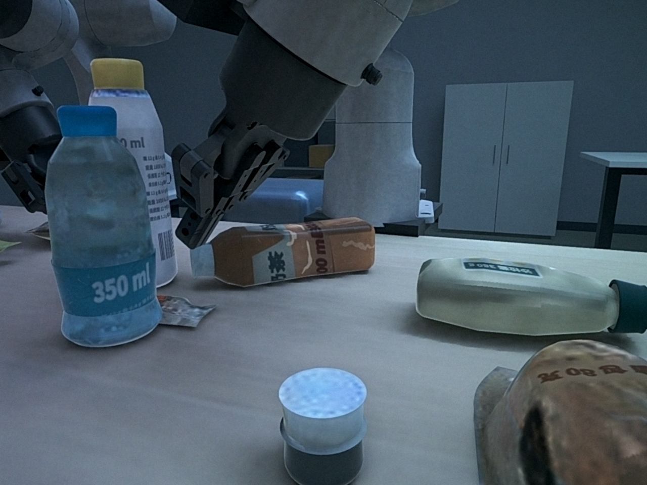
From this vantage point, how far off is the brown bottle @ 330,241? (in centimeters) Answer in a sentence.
The range from the camera to the brown bottle @ 330,241 is 45 cm.
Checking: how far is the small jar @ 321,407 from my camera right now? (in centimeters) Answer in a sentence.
The scene depth at the small jar @ 321,407 is 18 cm.
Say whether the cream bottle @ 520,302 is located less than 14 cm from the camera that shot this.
no
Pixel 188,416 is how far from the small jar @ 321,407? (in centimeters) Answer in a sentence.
As the crow flies, the small jar @ 321,407 to pixel 188,416 is 9 cm.
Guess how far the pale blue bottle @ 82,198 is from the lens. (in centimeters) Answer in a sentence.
The photo places the pale blue bottle @ 82,198 at a depth of 29 cm.
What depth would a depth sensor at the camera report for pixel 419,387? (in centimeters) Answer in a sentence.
In camera coordinates, pixel 419,387 has a depth of 27 cm.
